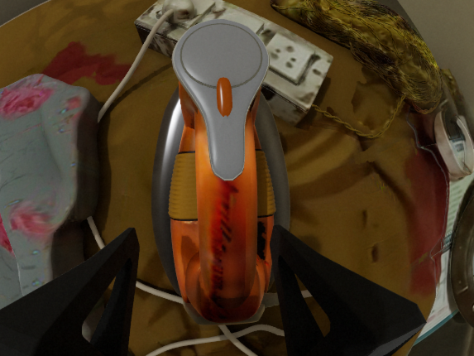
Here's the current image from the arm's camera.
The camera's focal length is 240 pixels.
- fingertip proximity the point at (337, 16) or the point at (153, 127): The point at (153, 127)
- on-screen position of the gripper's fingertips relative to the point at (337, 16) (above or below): Below
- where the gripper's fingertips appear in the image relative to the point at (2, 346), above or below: Above
